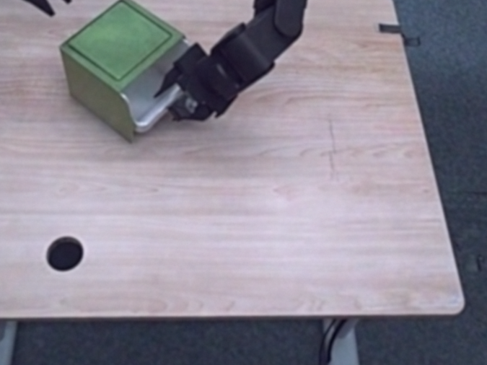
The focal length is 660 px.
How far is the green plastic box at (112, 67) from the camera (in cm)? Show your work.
Real span: about 18.2 cm
Opposite edges: (86, 108), (150, 12)
Span in pixels = sqrt((150 - 86)^2 + (108 - 12)^2) = 115 px
Distance = focal length * real span / span in pixels = 660 * 18.2 / 115 = 104.5 cm
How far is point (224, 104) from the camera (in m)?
0.953
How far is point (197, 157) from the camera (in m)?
1.015
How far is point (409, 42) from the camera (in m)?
1.231
